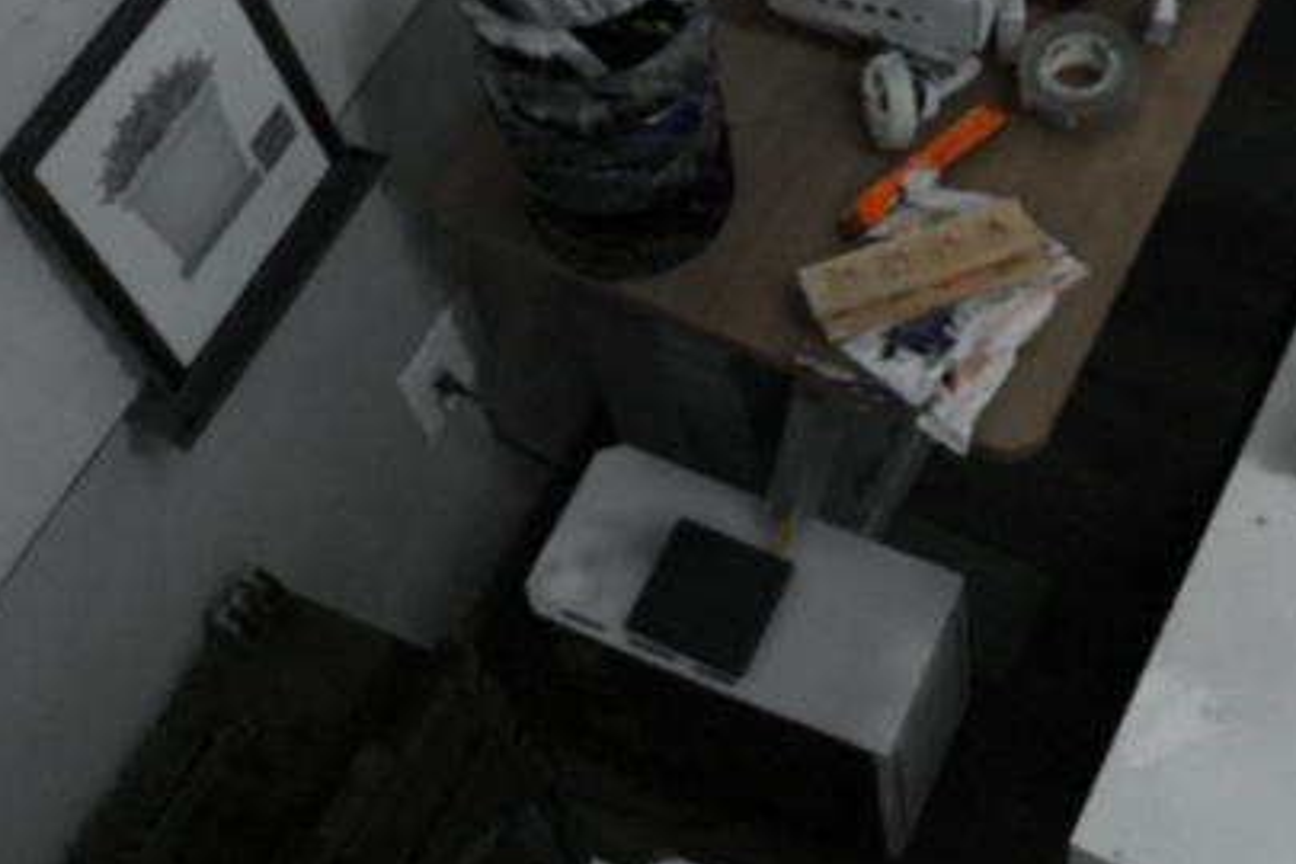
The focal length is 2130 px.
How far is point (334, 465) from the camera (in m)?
2.137
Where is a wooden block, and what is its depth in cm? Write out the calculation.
Position in the image: (945, 257)
Opposite edges: (811, 310), (1036, 235)
Apparent size = √((1036 − 811)² + (310 − 235)²) = 237 px
True size ≈ 21.6 cm
Depth = focal length × true size / apparent size = 2130 × 21.6 / 237 = 194.1 cm
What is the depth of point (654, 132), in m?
1.833
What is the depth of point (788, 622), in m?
2.197
